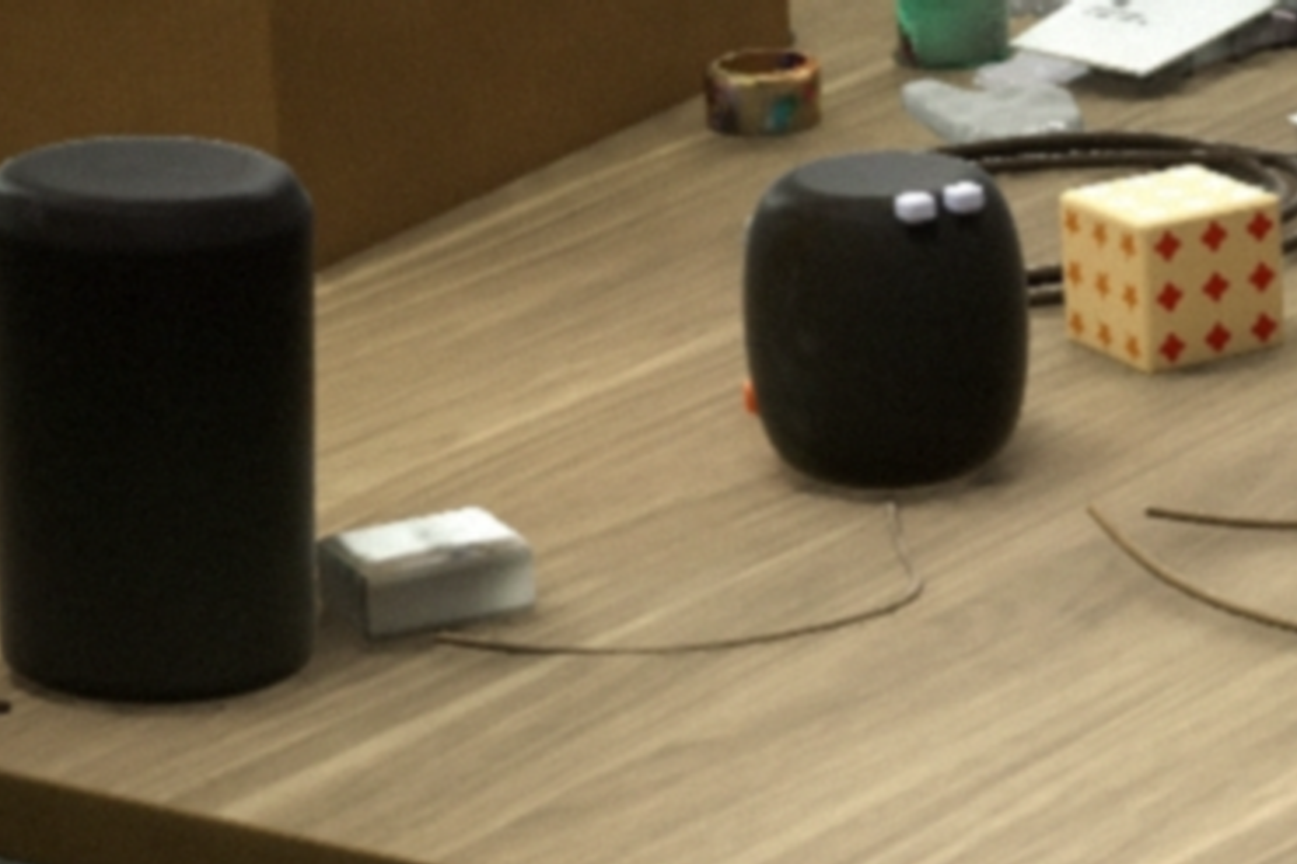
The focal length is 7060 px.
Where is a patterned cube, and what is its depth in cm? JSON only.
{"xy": [1130, 246], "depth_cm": 245.0}
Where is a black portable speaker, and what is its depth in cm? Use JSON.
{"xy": [865, 285], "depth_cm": 231.6}
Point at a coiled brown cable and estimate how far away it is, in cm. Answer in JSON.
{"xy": [1190, 152], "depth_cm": 270.9}
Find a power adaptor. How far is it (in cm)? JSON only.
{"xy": [375, 585], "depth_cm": 222.9}
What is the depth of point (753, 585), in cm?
227.3
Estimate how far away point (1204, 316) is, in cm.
246.3
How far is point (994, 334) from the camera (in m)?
2.336
